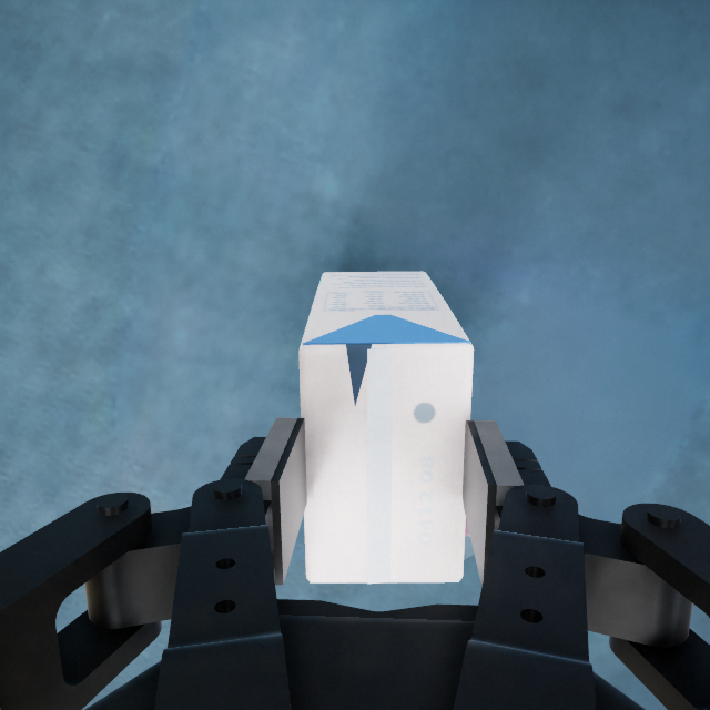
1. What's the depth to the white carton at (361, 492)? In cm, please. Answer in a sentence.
Looking through the camera, the white carton at (361, 492) is about 15.9cm away.
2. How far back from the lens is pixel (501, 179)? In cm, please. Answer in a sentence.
The range from the camera to pixel (501, 179) is 26.5cm.
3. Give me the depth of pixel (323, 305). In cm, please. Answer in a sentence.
The picture puts pixel (323, 305) at a depth of 19.0cm.
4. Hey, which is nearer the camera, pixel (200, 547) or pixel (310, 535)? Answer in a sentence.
Measured from the camera, the closer of pixel (200, 547) and pixel (310, 535) is pixel (200, 547).
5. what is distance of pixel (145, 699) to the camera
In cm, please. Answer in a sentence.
The estimated depth of pixel (145, 699) from the camera is 7.1cm.
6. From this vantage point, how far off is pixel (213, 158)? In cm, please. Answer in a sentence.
Judging by eye, pixel (213, 158) is 26.9cm from the camera.
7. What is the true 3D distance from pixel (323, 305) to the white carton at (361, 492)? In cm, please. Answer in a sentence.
Between pixel (323, 305) and the white carton at (361, 492), the distance is 5.8cm.
